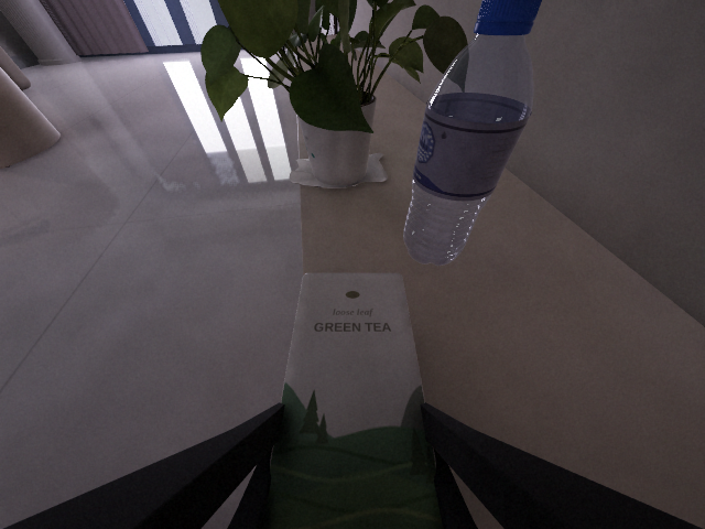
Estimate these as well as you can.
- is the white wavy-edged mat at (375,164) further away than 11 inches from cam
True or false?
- True.
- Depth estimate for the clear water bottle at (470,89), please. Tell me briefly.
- Somewhere near 5.3 inches.
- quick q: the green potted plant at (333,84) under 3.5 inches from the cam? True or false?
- False.
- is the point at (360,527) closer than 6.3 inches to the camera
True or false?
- True.
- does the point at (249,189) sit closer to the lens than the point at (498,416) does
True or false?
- False.
